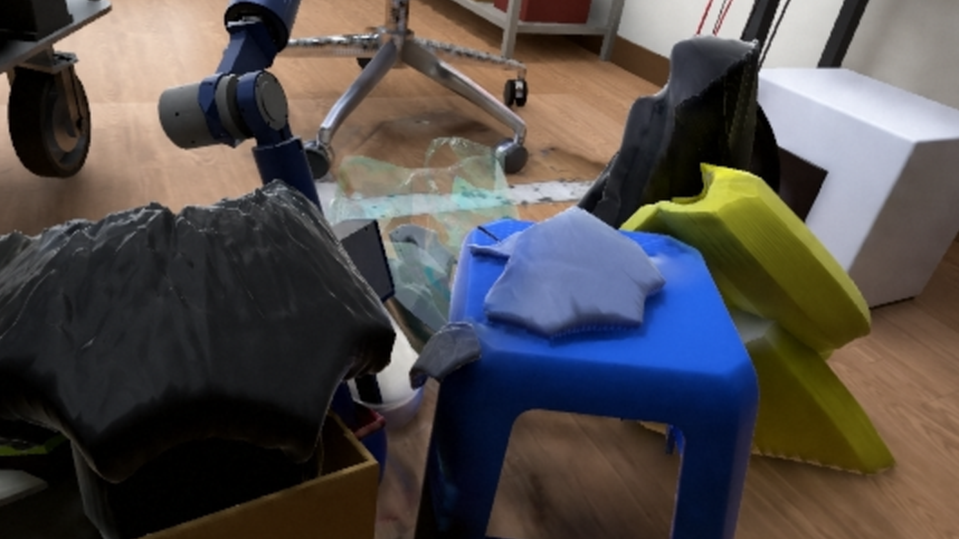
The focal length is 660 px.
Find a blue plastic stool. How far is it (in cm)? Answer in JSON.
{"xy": [484, 359], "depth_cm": 46.8}
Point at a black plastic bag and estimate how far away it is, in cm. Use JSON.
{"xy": [158, 400], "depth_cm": 29.7}
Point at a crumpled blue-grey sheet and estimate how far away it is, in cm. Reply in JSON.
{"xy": [561, 263], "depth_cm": 49.9}
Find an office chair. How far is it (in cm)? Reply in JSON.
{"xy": [380, 46], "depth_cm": 147.5}
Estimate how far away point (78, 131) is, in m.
1.066
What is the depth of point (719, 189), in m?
0.610
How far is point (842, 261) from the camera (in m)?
1.011
